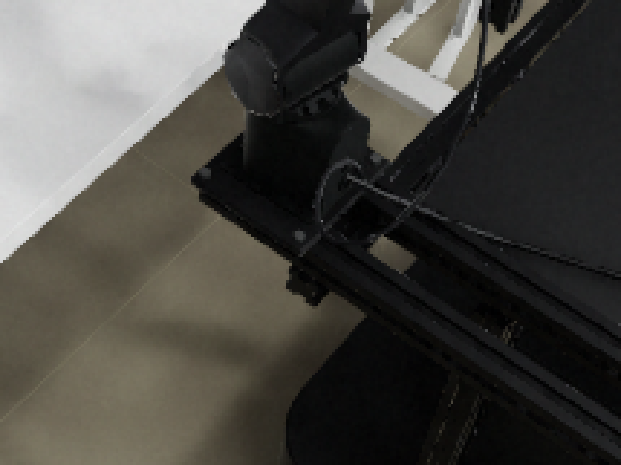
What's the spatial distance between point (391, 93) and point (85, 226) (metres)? approximately 0.56 metres
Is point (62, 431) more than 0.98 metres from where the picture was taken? yep
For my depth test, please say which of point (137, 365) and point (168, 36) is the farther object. point (137, 365)
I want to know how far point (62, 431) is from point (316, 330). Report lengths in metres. approximately 0.38 metres
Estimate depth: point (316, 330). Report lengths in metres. approximately 1.75 metres
